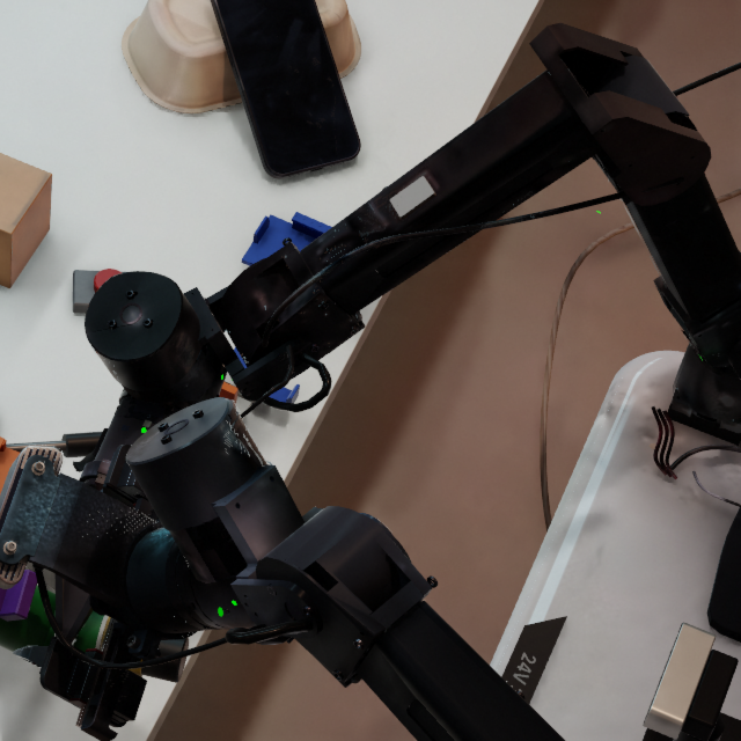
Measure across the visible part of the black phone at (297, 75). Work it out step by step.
Real span ≈ 8.1 cm
Endpoints: (239, 94), (335, 63)
Apparent span = sqrt((335 - 239)^2 + (94 - 63)^2) = 101 px
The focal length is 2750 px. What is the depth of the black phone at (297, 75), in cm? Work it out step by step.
Depth = focal length * real span / apparent span = 2750 * 8.1 / 101 = 220.5 cm
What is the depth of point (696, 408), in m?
1.97
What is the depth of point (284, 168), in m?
2.10
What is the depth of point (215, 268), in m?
2.05
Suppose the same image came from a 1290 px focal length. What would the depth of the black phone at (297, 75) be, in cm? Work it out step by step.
Depth = focal length * real span / apparent span = 1290 * 8.1 / 101 = 103.5 cm
